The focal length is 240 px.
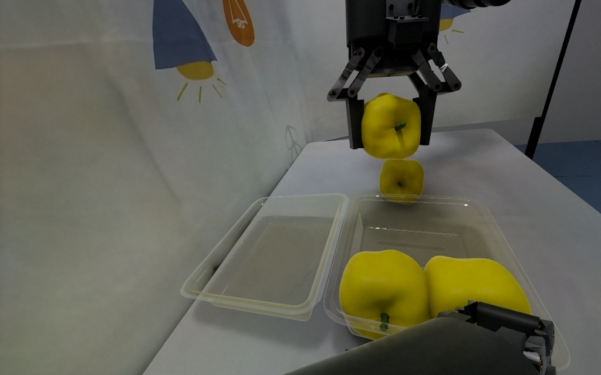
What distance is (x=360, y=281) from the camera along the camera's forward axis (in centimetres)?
19.7

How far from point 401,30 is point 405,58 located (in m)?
0.05

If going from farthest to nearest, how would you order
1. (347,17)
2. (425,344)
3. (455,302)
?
(347,17) > (455,302) > (425,344)

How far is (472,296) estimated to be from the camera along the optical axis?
0.573ft

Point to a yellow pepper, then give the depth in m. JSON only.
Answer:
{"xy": [394, 116], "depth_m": 0.256}

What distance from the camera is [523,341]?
0.09 m

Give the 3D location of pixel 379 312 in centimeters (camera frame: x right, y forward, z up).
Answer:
(6.6, 19.9, -10.5)

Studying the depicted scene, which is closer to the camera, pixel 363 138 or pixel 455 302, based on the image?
pixel 455 302

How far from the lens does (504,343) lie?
74mm

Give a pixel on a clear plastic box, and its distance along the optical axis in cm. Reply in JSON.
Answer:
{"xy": [252, 259], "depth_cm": 34.8}

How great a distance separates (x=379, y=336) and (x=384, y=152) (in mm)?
180

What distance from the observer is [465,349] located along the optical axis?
64 millimetres

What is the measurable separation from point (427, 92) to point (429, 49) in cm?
4.2

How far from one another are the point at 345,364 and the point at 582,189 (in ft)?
7.18

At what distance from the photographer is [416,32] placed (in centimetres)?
21.2

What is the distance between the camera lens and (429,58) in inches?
9.87

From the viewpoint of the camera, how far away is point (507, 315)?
120 millimetres

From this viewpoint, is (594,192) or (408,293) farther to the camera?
(594,192)

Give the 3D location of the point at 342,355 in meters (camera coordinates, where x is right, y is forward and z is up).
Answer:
(0.010, 0.056, -0.040)
